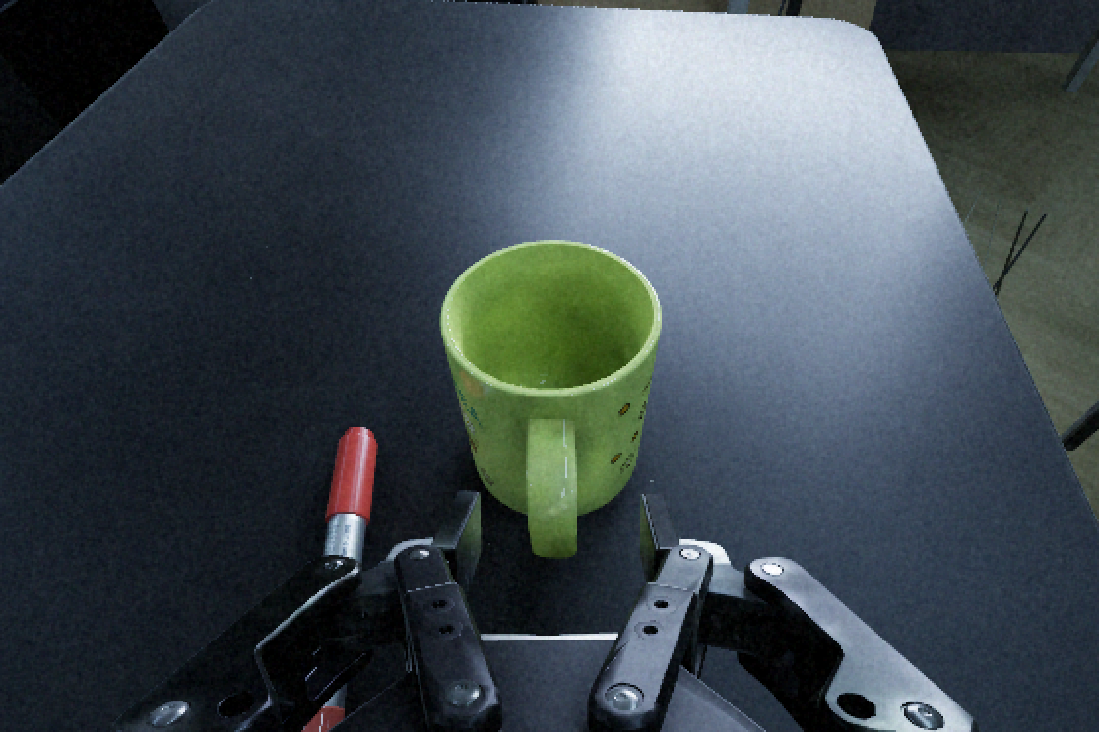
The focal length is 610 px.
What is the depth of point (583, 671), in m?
0.11
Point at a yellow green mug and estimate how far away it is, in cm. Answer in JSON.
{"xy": [568, 321], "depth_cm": 29.0}
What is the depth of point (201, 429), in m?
0.32
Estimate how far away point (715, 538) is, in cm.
28.4
